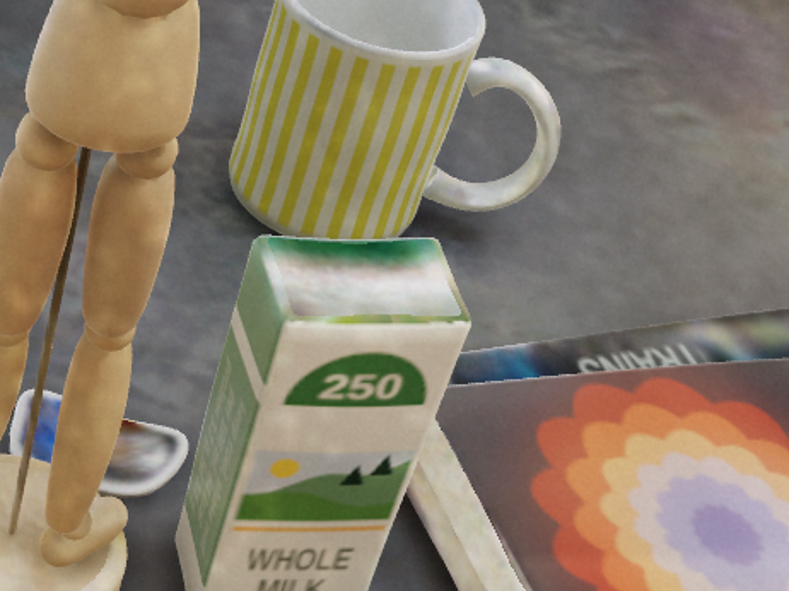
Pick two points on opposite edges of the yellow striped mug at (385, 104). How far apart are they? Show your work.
True size ≈ 12.2 cm
Edges: (254, 69), (558, 152)
Apparent size = √((558 − 254)² + (152 − 69)²) = 315 px
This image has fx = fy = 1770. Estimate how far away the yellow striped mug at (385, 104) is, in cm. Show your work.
Distance = focal length × true size / apparent size = 1770 × 12.2 / 315 = 68.6 cm
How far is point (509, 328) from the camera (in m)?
0.690
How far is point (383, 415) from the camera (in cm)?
49.2
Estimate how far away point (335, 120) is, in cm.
66.0
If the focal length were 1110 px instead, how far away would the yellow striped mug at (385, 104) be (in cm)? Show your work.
Distance = focal length × true size / apparent size = 1110 × 12.2 / 315 = 43.0 cm
